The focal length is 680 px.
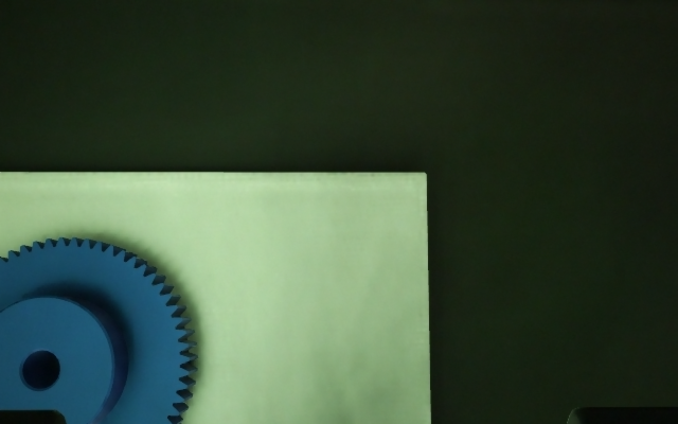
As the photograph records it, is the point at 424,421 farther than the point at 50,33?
No

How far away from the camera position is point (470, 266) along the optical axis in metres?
0.182

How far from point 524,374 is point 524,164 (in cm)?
5.6

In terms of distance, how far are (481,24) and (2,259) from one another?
14.1 centimetres

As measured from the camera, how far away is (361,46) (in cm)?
19.1

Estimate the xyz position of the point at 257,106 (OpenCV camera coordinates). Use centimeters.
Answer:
(-2.3, -2.9, 18.9)

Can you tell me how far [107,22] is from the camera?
0.192m

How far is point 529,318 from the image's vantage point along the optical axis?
0.590ft

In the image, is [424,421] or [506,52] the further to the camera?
[506,52]

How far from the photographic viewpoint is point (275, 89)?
0.621 feet

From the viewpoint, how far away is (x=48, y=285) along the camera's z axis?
165 millimetres

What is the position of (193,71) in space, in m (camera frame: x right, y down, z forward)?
(-0.041, -0.039, 0.190)

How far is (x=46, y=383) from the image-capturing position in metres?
0.160

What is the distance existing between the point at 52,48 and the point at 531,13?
0.445 feet

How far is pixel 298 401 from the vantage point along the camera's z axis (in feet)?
0.561

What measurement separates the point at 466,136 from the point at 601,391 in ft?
0.250

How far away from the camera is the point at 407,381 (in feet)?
0.563

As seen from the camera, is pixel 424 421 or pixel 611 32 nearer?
pixel 424 421

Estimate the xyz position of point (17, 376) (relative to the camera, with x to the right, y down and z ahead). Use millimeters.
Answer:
(-72, 37, 152)

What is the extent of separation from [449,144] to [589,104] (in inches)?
1.61

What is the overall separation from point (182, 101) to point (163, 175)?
2.3cm
